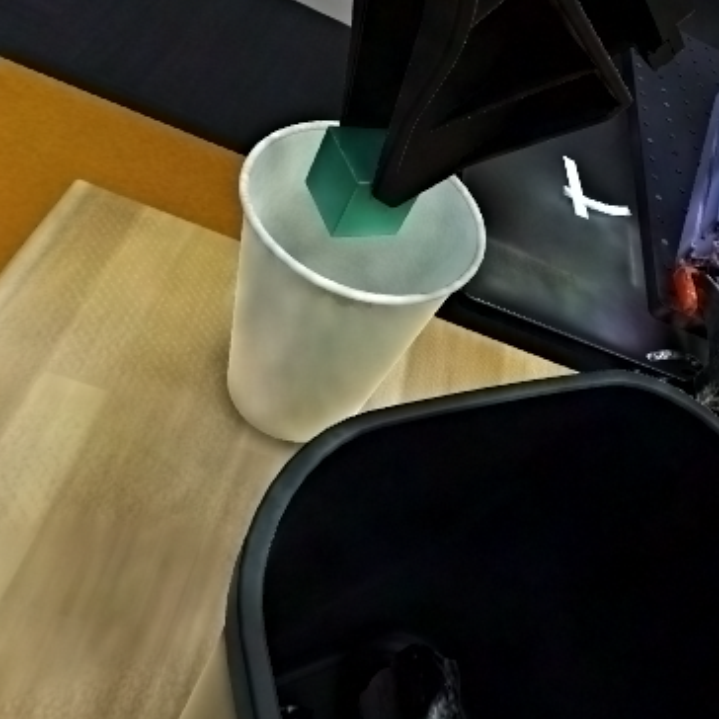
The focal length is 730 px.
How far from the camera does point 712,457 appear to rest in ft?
0.587

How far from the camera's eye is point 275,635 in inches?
9.47

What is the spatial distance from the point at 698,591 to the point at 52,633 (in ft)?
0.659

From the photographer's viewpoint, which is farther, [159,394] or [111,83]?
[111,83]

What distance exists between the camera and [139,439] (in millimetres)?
310

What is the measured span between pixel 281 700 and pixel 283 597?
0.079 metres

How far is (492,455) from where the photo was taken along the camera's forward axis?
0.594 feet

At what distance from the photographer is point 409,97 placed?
182mm

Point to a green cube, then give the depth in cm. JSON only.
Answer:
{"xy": [344, 198], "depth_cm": 22.3}

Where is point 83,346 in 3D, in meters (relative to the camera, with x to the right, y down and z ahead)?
(-0.110, -0.008, 0.324)

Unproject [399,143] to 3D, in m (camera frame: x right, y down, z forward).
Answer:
(0.012, -0.060, 0.197)

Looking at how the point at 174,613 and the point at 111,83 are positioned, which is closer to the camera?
the point at 174,613

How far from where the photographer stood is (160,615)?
0.280m

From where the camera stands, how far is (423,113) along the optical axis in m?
0.191

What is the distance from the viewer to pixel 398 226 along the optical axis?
243mm

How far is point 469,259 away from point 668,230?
0.306 metres

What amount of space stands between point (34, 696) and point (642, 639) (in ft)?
0.602

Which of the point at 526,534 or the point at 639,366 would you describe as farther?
the point at 639,366
